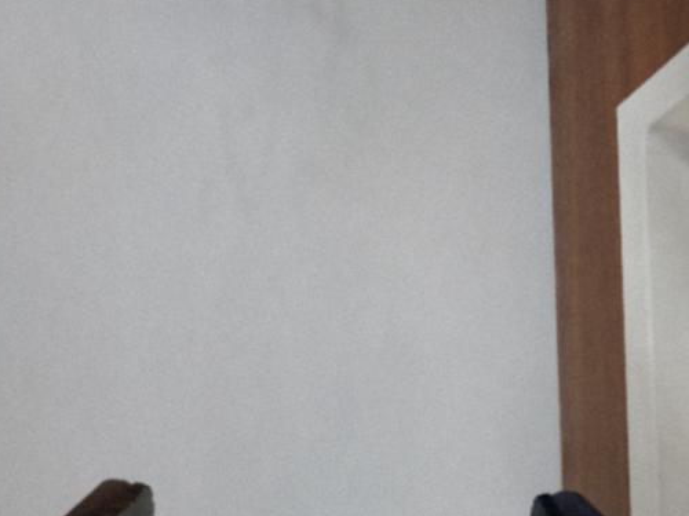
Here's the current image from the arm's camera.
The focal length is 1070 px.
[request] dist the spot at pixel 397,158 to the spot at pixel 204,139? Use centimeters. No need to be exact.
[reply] 11 cm or so.
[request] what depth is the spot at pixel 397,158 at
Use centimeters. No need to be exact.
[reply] Its depth is about 62 cm.
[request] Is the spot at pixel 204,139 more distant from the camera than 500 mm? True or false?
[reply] true
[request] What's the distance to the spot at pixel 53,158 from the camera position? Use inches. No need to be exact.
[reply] About 23 in.
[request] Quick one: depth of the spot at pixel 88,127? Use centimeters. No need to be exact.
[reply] 59 cm or so.
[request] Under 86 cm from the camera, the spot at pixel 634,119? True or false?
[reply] true
